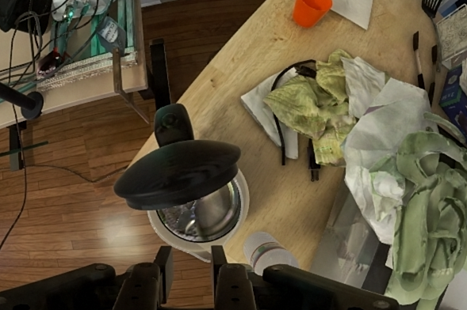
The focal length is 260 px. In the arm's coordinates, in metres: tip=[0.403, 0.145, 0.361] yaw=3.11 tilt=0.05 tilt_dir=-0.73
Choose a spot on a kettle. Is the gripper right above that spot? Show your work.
Kettle: pixel (217, 209)
Spot straight below the gripper: (203, 211)
Error right in the image ~ 0.024 m
Error up in the image ~ 0.003 m
Image right, in the arm's axes = (cos(yaw), sin(yaw)) = (cos(3.11), sin(3.11)) = (-1.000, 0.032)
Image up, in the arm's axes = (-sin(yaw), cos(yaw)) = (-0.032, -1.000)
Move = error right * image right + error up * image up = 0.024 * (-1.000, 0.032) + 0.003 * (-0.032, -1.000) = (-0.024, -0.002) m
Goal = tip + move = (0.403, 0.145) + (-0.024, -0.002) = (0.379, 0.143) m
Length of the move = sqrt((-0.024)**2 + (-0.002)**2) = 0.024 m
Lined up (within 0.02 m)? 0.024 >= 0.02, so no
